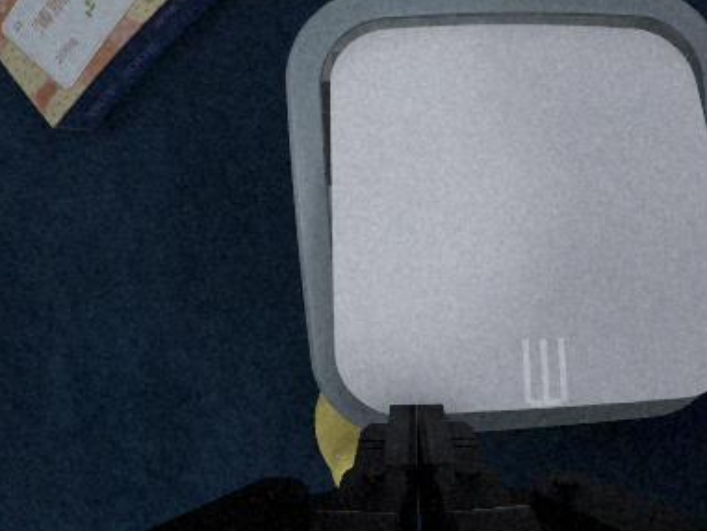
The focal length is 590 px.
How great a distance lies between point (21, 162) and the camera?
0.36m

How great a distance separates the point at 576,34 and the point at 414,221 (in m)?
0.08

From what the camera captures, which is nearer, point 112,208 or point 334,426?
point 334,426

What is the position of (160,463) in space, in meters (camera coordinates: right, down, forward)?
(-0.138, 0.137, 0.387)

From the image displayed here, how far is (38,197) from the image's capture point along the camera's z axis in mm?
365

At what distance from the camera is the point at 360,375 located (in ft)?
0.51

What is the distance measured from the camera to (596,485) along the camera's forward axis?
9.5 cm

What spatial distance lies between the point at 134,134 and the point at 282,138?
0.10 metres

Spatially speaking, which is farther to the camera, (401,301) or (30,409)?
(30,409)

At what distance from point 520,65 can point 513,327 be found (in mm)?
79

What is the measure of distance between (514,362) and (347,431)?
146 mm

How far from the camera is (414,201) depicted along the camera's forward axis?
6.40 inches

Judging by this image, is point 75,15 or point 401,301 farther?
point 75,15

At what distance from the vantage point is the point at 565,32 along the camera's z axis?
0.554 ft

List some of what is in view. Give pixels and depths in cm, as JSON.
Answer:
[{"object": "white bin", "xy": [472, 121], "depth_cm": 16.6}]

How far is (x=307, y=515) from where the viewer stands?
100mm

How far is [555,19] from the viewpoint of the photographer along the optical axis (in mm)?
194

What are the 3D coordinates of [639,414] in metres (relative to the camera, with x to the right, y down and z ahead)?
(0.096, 0.048, 0.178)
